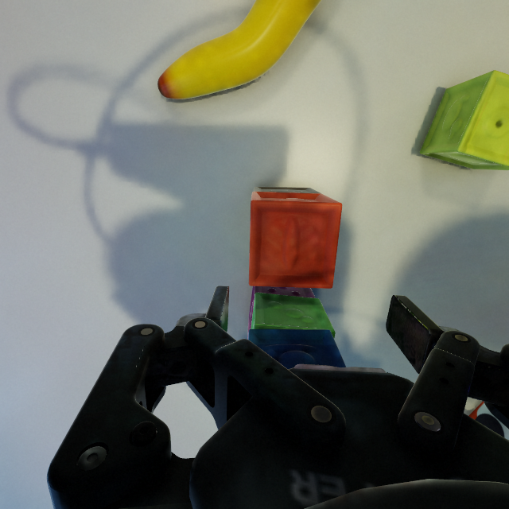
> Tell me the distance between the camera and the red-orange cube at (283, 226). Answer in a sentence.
Along the camera's viewing axis, the red-orange cube at (283, 226) is 17.7 cm out.
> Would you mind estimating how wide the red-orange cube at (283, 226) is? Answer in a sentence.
The red-orange cube at (283, 226) has a width of 5.3 cm.
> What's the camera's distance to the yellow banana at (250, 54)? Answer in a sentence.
In camera coordinates, the yellow banana at (250, 54) has a depth of 21.0 cm.
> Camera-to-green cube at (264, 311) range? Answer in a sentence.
The estimated depth of the green cube at (264, 311) from the camera is 21.8 cm.
